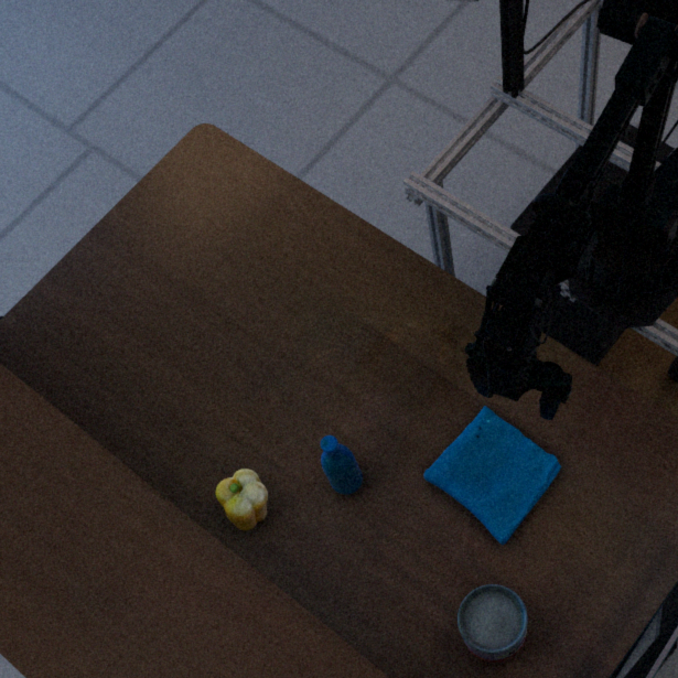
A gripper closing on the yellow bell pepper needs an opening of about 4.8 cm.
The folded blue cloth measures 10.8 cm across.
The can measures 6.6 cm across.
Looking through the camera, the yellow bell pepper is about 108.1 cm away.
